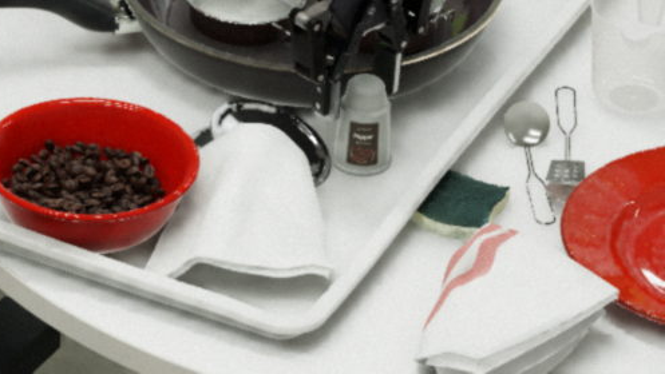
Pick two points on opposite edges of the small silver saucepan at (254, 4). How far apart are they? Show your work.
Real size ≈ 9.3 cm
Endpoints: (188, 4), (305, 4)
Size in the image = 305 - 188 = 117 px
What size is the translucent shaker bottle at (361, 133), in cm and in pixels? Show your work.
Real size ≈ 7.8 cm
Endpoints: (361, 74), (361, 175)
Size in the image = 175 - 74 = 101 px
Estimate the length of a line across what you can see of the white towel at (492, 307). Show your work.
Real size ≈ 10.4 cm
Endpoints: (443, 282), (572, 350)
Size in the image = √((572 - 443)² + (350 - 282)²) = 146 px
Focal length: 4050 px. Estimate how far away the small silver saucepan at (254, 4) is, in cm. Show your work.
Depth = focal length × real size / size in the image = 4050 × 9.3 / 117 = 321.9 cm
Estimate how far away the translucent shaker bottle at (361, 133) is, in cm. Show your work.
Depth = focal length × real size / size in the image = 4050 × 7.8 / 101 = 312.8 cm
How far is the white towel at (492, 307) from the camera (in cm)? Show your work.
Depth = focal length × real size / size in the image = 4050 × 10.4 / 146 = 288.5 cm
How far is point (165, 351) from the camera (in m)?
2.880
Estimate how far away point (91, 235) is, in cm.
293.8
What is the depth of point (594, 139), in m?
3.139
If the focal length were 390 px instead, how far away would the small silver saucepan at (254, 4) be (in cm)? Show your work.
Depth = focal length × real size / size in the image = 390 × 9.3 / 117 = 31.0 cm
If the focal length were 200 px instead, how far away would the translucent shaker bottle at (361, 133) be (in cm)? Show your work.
Depth = focal length × real size / size in the image = 200 × 7.8 / 101 = 15.4 cm
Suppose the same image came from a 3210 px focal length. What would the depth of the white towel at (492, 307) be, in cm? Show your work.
Depth = focal length × real size / size in the image = 3210 × 10.4 / 146 = 228.7 cm
